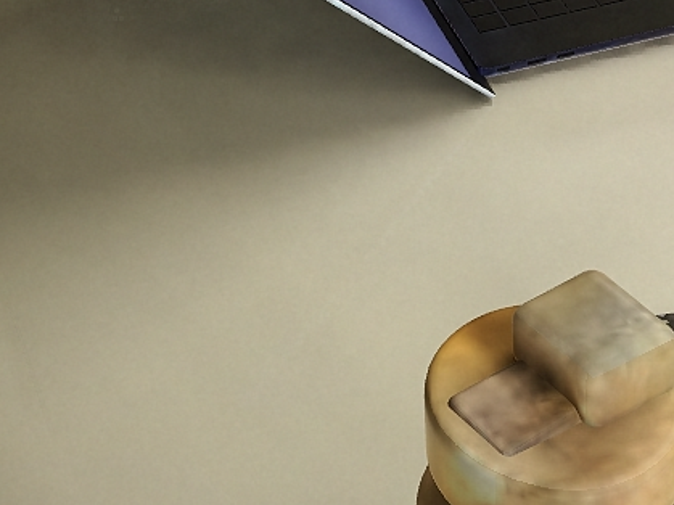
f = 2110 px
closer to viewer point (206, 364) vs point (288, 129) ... point (206, 364)
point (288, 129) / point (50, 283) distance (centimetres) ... 17.7
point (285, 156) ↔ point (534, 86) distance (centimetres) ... 15.2
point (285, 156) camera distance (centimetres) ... 114.7
